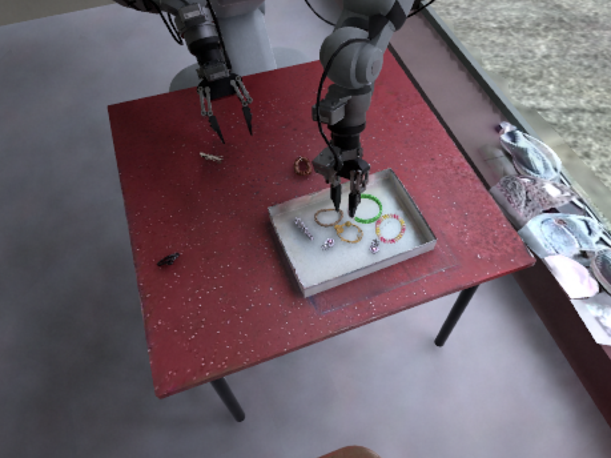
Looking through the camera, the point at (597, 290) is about 1.34 m away.
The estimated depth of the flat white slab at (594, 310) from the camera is 1.30 m.
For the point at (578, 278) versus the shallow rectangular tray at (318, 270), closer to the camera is the shallow rectangular tray at (318, 270).
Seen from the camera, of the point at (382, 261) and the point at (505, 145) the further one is the point at (505, 145).
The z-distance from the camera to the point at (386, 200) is 1.05 m.
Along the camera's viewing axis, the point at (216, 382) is 1.04 m out.
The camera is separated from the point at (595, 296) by 1.31 m.
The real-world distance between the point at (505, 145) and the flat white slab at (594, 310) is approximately 0.63 m.
